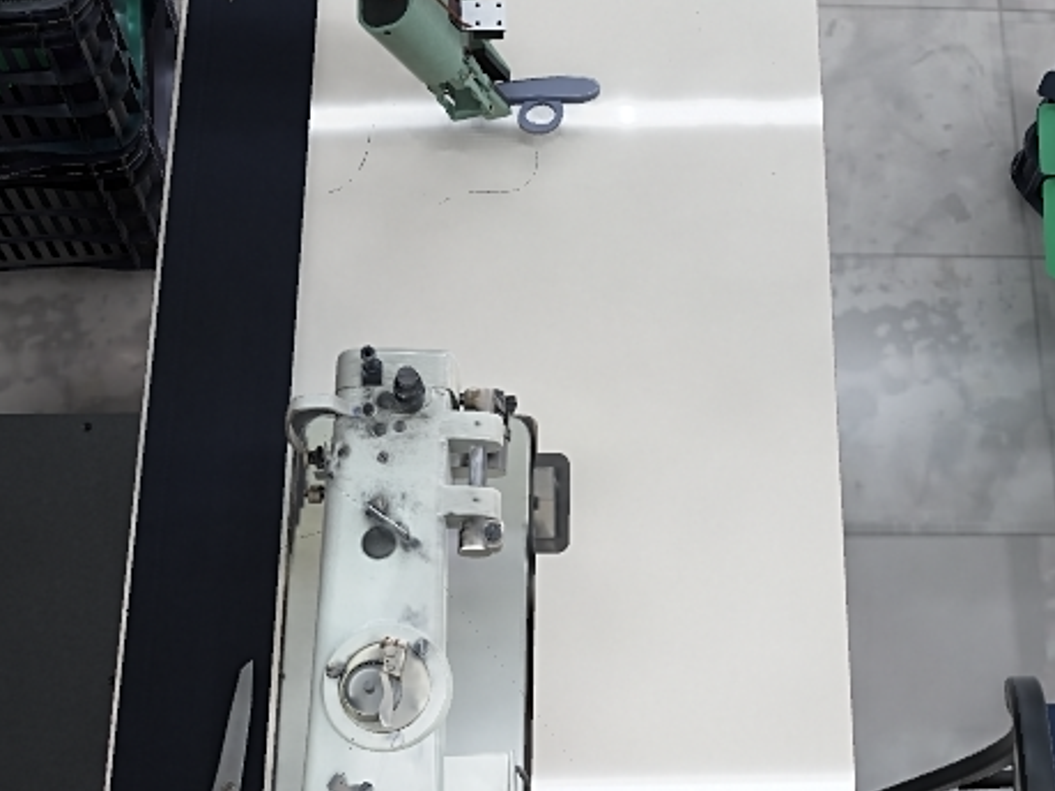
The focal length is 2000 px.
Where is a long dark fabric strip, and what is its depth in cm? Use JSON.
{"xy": [212, 327], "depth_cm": 156.3}
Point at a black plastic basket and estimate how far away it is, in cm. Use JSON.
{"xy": [79, 56], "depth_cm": 199.4}
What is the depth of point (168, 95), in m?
2.432
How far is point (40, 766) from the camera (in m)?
1.836
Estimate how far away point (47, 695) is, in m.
1.862
